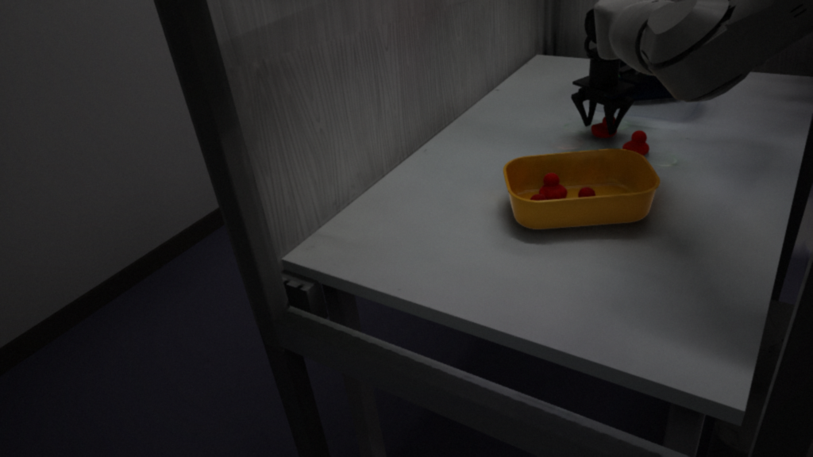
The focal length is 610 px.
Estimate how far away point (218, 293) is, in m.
2.20
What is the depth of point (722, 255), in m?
0.90
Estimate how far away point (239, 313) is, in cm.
208.7
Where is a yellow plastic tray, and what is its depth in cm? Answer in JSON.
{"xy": [629, 184], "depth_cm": 108.3}
